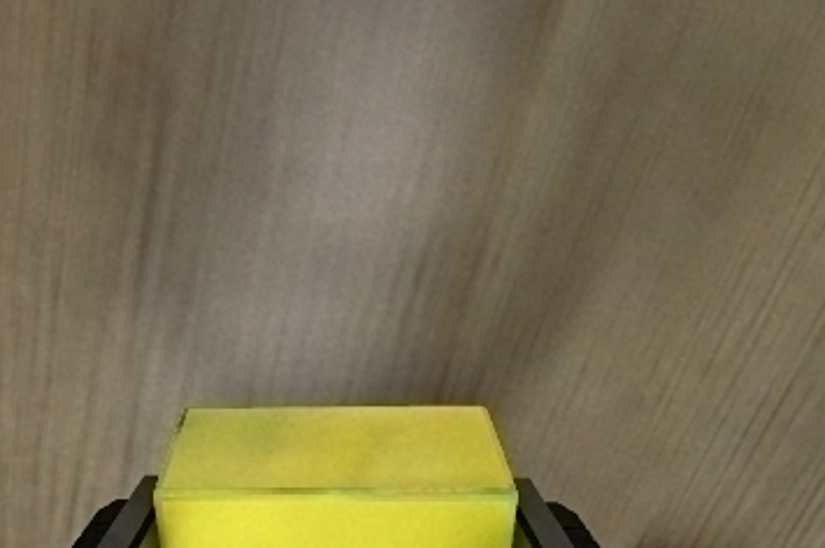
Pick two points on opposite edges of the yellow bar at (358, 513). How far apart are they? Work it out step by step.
Actual span ≈ 6.0 cm
Opposite edges: (155, 513), (515, 513)
Span in the image = 515 - 155 = 360 px
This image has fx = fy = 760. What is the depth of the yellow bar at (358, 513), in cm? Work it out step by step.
Depth = focal length * actual span / span in the image = 760 * 6.0 / 360 = 12.7 cm
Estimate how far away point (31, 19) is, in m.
0.143
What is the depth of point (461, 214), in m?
0.157
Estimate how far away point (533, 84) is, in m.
0.147
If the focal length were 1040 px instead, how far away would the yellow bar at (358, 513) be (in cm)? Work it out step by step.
Depth = focal length * actual span / span in the image = 1040 * 6.0 / 360 = 17.3 cm
